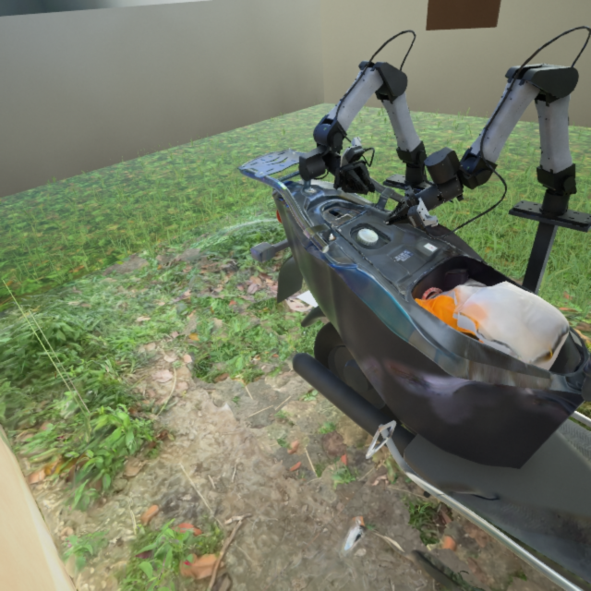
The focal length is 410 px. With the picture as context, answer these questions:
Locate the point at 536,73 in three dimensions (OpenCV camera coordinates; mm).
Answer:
(532, -491, 908)

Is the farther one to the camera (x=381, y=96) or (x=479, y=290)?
(x=381, y=96)

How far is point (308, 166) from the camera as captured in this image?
1172 mm

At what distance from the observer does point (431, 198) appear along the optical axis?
3.486 ft

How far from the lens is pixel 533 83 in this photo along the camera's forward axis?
923mm

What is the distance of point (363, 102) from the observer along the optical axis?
3.854 ft

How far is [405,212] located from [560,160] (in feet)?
1.369

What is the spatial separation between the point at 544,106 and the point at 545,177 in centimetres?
20.1

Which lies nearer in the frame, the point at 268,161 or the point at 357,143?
the point at 357,143

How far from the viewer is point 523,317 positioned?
946mm

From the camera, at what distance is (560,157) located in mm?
1062

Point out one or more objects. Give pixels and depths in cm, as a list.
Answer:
- white bag (517, 323): 93.6 cm
- black plastic panel (399, 265): 112.6 cm

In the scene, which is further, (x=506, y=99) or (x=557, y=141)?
(x=557, y=141)

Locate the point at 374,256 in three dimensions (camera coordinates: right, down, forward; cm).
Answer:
(22.1, -11.0, 114.8)

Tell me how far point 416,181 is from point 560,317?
2.253 ft

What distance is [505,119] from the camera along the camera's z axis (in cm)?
97.7

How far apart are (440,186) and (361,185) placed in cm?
20.5

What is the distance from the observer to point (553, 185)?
1102 mm
